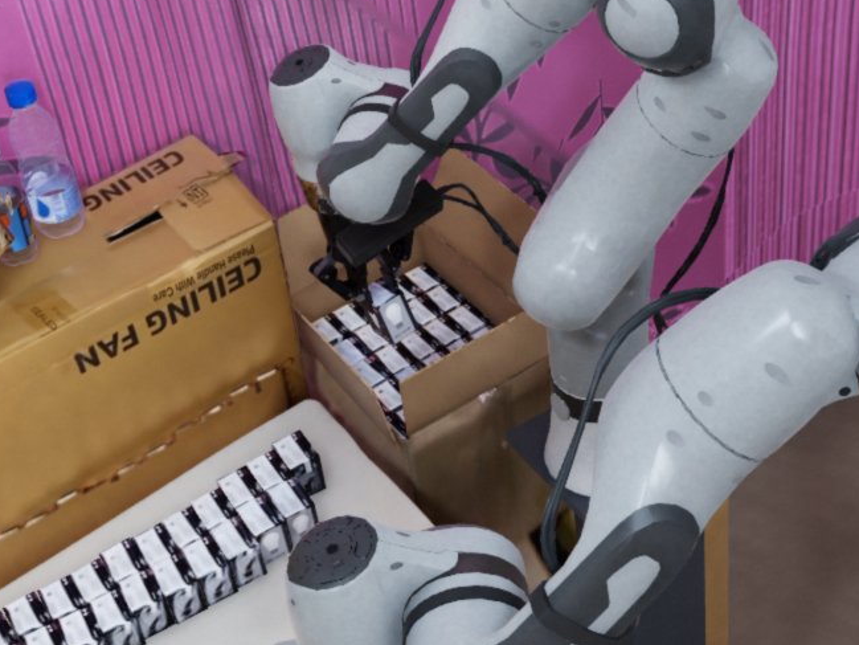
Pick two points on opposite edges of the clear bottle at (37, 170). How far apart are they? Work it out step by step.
Real span ≈ 5.6 cm
Opposite edges: (19, 176), (69, 161)
Apparent span = √((69 − 19)² + (176 − 161)²) = 52 px
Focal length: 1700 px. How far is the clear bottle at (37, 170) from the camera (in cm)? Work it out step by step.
Distance = focal length × real span ÷ apparent span = 1700 × 5.6 ÷ 52 = 183.1 cm
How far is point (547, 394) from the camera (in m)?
2.151
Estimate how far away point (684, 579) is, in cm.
210.7
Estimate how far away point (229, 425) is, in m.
2.063
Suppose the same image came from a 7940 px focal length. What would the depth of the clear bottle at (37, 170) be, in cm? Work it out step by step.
Distance = focal length × real span ÷ apparent span = 7940 × 5.6 ÷ 52 = 855.1 cm
